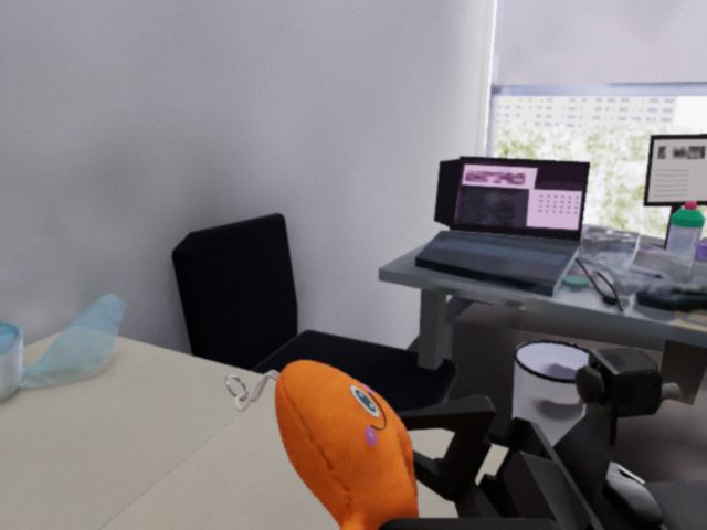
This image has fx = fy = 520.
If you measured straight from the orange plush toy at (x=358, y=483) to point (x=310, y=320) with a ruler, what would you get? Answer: 137.9 centimeters.
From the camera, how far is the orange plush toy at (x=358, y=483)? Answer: 22.3 centimeters.
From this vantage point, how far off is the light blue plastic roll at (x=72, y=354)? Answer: 71.6 centimeters.
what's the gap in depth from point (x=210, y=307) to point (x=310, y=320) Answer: 47.6 centimeters.
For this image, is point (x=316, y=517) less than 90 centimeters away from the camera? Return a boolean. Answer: True
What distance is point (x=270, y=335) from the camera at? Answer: 134.9 centimeters.
